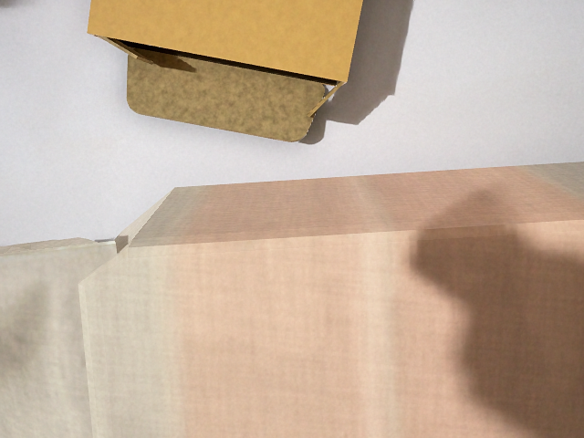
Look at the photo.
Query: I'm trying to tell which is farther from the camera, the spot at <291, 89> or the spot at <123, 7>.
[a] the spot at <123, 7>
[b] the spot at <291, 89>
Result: b
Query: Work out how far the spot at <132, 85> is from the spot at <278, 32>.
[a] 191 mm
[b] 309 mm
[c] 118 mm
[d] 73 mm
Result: d
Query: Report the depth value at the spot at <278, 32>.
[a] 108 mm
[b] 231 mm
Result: b
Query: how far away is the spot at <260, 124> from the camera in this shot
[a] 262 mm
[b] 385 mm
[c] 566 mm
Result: a
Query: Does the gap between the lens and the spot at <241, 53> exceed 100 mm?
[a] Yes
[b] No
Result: a
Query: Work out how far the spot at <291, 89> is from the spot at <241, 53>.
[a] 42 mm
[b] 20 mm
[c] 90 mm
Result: a
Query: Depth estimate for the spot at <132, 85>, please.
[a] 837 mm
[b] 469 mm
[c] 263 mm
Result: c
